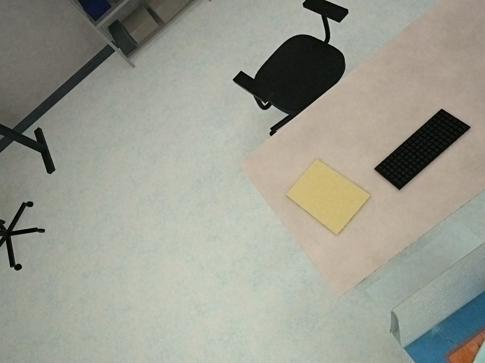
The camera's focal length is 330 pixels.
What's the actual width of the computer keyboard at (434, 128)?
Approximately 0.13 meters.
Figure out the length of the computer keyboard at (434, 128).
Approximately 0.36 meters.
